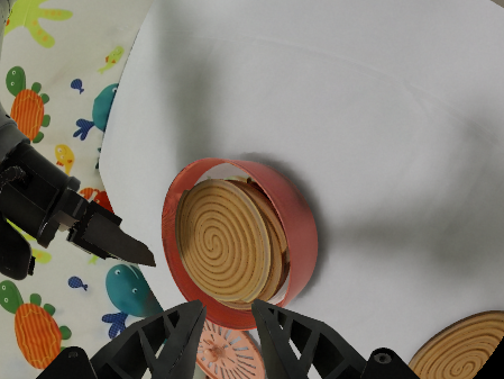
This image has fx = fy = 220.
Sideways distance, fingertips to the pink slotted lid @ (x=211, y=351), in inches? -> Left 0.9 in
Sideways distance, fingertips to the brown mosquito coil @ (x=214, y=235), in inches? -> Left 0.5 in
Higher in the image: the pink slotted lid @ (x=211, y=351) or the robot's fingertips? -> The robot's fingertips
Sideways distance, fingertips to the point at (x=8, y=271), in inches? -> Left 6.8 in
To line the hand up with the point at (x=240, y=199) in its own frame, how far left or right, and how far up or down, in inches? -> Right 0.4 in and up 1.7 in
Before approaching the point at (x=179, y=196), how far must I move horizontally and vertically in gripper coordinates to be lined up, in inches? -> Left 2.2 in and up 1.5 in
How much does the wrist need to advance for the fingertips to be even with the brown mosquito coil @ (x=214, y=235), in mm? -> 98 mm
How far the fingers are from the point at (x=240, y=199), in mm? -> 91 mm
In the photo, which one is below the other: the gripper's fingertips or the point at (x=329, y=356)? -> The point at (x=329, y=356)
